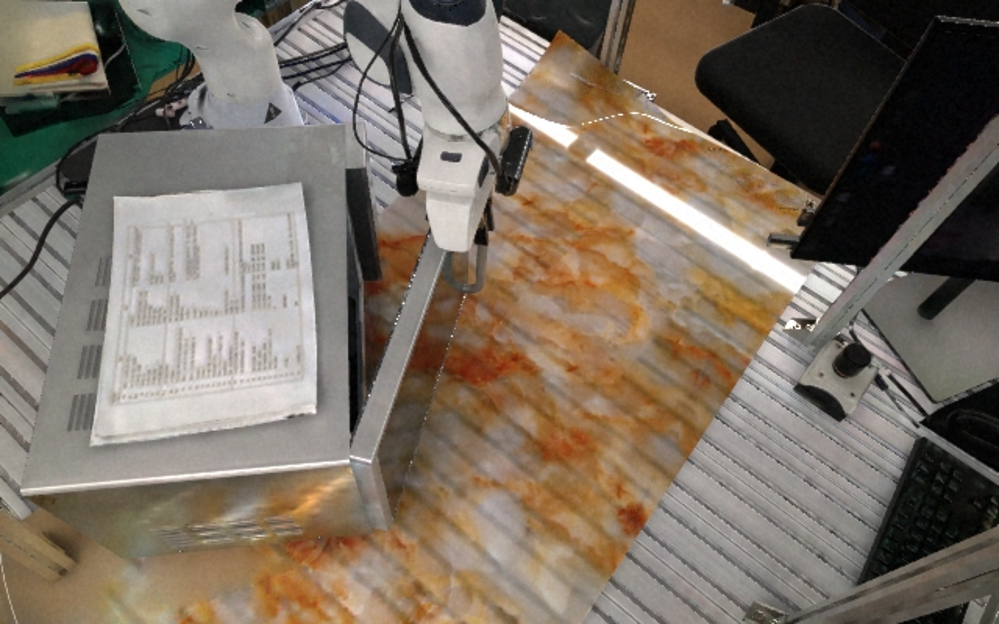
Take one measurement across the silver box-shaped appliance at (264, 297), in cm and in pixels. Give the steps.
Actual span ≈ 50.3 cm
Edge pixels: (229, 547), (289, 125)
Span in the image = √((289 − 229)² + (547 − 125)²) = 426 px
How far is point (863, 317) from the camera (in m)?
1.14
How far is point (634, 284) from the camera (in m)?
1.15
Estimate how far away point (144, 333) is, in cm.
75.0
